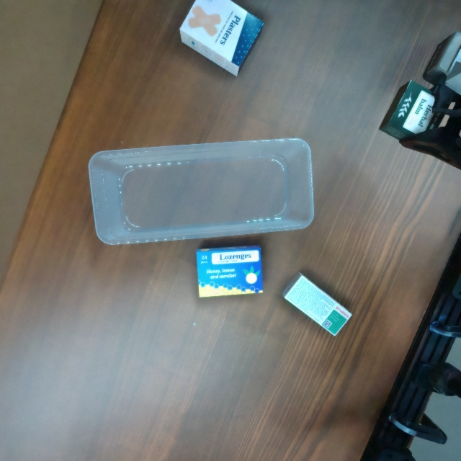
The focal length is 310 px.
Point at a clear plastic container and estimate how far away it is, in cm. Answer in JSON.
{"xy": [238, 182], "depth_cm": 54.8}
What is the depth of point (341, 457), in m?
0.611
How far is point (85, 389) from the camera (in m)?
0.566
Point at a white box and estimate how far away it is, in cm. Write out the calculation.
Pixel: (315, 305)
Opposite edges: (289, 283), (343, 325)
Apparent size = sqrt((343 - 289)^2 + (325 - 283)^2) = 68 px
Physical size ≈ 12.2 cm
Depth = focal length * physical size / apparent size = 310 * 12.2 / 68 = 55.6 cm
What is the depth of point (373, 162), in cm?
56.3
